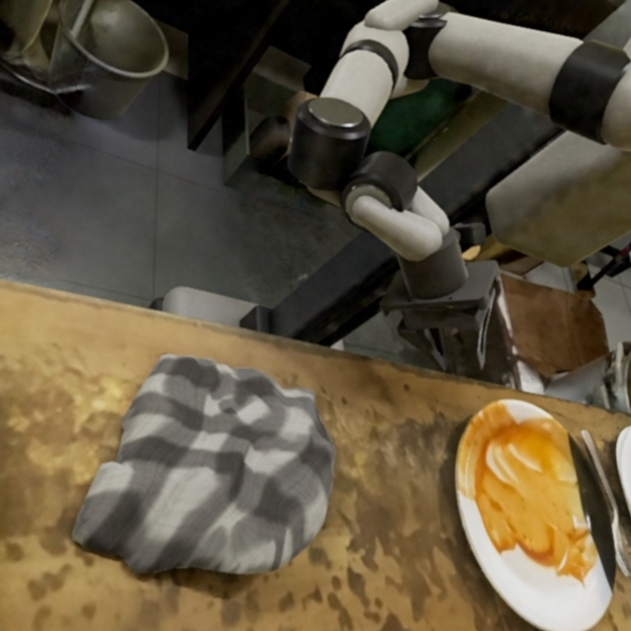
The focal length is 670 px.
Camera distance of the spot at column 128, row 482 in centimetres?
=> approximately 50.1 cm
How far away does the grey checked cloth at column 177, row 460 sit from the point where this was shot in centimetres?
=> approximately 52.0 cm
does the plate at column 527, row 542 exceed 130 cm in distance from the camera
True or false?
=> false
The spot at column 275, row 564 closer than the spot at column 416, row 425? True or false?
=> true
How far is the grey checked cloth at column 177, row 460 away from the plate at column 527, row 542 in centimetres?
=> approximately 43.5 cm
the spot at column 92, row 621 further from lens than the spot at column 286, row 382
True or false?
=> false
i need the depth for the spot at column 549, row 371
Give it in centimetres.
=> approximately 209.2 cm
